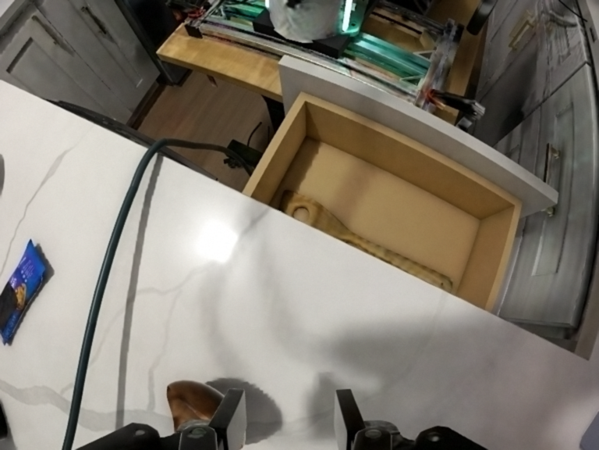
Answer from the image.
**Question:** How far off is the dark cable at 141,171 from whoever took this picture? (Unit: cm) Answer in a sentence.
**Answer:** From where the picture was taken, the dark cable at 141,171 is about 24.3 cm away.

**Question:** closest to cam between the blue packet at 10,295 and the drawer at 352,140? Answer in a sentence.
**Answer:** Between the drawer at 352,140 and the blue packet at 10,295, the nearer to the camera turns out to be the blue packet.

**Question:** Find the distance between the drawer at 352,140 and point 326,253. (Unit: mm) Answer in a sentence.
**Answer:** The distance of the drawer at 352,140 from point 326,253 is about 246 mm.

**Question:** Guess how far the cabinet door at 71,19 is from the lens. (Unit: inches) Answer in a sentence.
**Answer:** The depth of the cabinet door at 71,19 is 25.1 in.

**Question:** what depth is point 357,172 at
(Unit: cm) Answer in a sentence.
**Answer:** Measured from the camera, point 357,172 is 47.4 cm away.

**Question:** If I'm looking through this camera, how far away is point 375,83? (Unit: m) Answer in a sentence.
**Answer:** The distance from the camera to point 375,83 is 0.449 m.

